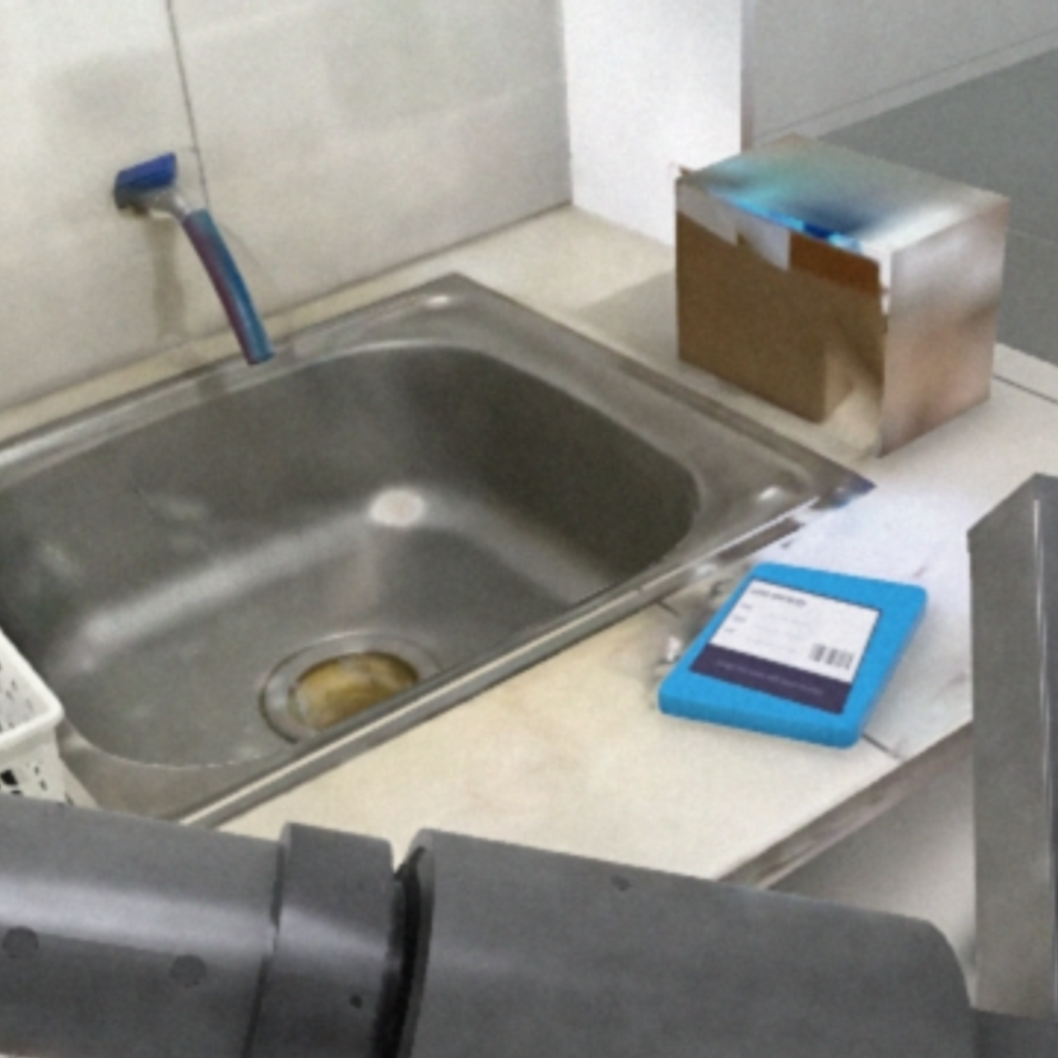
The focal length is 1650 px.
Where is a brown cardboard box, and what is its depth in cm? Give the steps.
Position in the image: (789, 263)
Opposite edges: (676, 247), (996, 343)
Size in pixels = √((996 − 676)² + (343 − 247)²) = 334 px
Actual size ≈ 19.6 cm
Distance from the camera = focal length × actual size / size in pixels = 1650 × 19.6 / 334 = 96.8 cm
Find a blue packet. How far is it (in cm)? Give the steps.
Position in the image: (797, 650)
Opposite edges: (702, 633), (896, 670)
Size in pixels = √((896 − 702)² + (670 − 633)²) = 197 px
Actual size ≈ 9.2 cm
Distance from the camera = focal length × actual size / size in pixels = 1650 × 9.2 / 197 = 77.1 cm
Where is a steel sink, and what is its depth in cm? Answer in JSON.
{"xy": [213, 568], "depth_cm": 112.1}
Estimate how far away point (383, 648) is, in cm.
107.8
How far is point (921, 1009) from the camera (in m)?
0.301
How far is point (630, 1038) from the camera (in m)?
0.286
